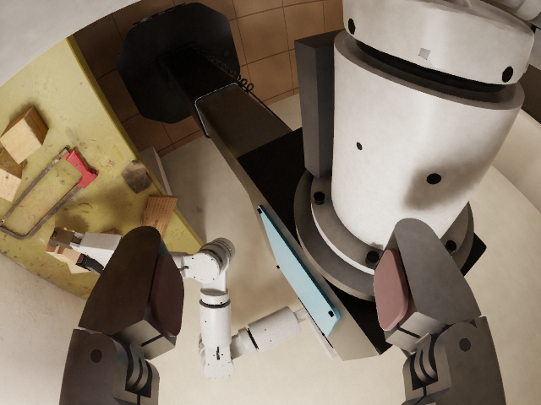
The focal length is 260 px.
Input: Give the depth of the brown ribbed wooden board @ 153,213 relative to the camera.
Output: 0.756 m
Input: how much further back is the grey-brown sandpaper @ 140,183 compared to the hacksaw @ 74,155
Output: 0.186 m
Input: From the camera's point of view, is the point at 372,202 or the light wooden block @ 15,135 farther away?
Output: the light wooden block @ 15,135
